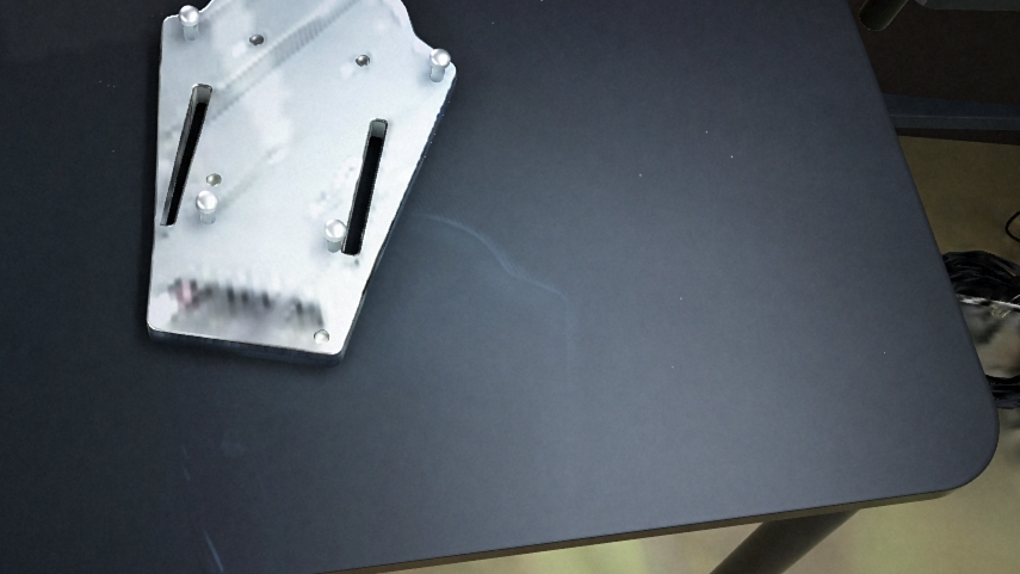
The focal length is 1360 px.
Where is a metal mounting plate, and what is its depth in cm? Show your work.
Location: (338, 51)
Edges: (157, 139), (417, 175)
Span in the image = √((417 − 157)² + (175 − 139)²) = 262 px
Real span ≈ 15.9 cm
Depth = focal length × real span / span in the image = 1360 × 15.9 / 262 = 82.5 cm
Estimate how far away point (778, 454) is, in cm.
79.0
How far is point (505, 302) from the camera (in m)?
0.82
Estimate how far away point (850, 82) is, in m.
0.92
